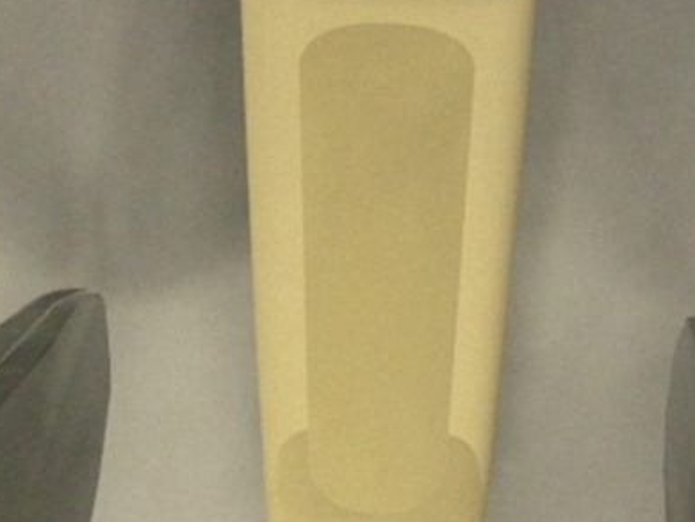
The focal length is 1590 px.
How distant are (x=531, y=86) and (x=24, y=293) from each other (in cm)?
5.8

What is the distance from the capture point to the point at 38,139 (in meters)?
0.14

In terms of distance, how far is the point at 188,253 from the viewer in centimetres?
15.6

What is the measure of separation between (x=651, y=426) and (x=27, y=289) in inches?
2.67

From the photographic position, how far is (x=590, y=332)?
6.35 inches

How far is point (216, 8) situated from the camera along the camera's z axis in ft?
0.43

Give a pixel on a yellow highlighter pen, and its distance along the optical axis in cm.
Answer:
[366,396], 14.7 cm

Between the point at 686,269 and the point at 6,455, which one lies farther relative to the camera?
the point at 686,269

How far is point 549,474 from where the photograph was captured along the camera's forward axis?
181 mm

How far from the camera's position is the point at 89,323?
0.475ft

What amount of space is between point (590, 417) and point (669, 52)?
0.05m

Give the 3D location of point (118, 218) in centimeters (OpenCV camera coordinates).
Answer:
(-2.2, -0.4, 15.3)

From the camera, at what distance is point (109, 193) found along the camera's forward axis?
15.0cm

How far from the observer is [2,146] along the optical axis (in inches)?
5.76

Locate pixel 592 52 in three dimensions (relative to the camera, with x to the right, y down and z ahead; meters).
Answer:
(0.021, -0.018, 0.133)

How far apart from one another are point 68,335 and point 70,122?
21 mm
